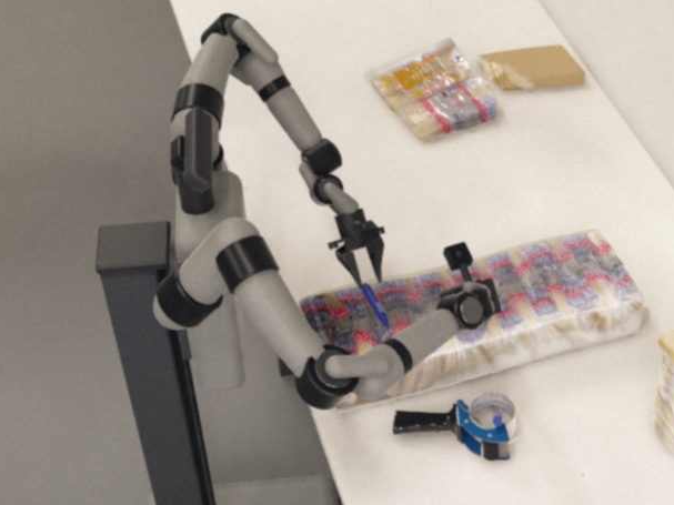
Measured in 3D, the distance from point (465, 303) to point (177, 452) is 2.6 feet.
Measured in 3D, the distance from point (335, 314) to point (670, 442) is 2.2 feet.
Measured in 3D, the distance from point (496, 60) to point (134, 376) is 4.2 feet.
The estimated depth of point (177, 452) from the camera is 8.5 feet.
